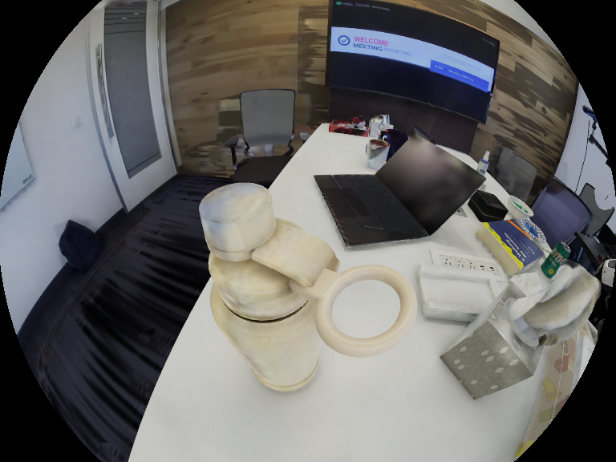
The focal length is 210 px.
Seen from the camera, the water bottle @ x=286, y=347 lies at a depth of 11.7 cm.
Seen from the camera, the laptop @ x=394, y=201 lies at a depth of 59.0 cm.
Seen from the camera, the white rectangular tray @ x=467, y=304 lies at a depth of 31.6 cm.
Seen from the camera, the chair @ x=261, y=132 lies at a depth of 151.0 cm.
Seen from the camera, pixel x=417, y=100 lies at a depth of 114.6 cm.
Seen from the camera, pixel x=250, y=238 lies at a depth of 10.0 cm.
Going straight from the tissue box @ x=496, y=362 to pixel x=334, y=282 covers 28.2 cm.
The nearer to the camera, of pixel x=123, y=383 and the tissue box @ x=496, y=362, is the tissue box @ x=496, y=362.
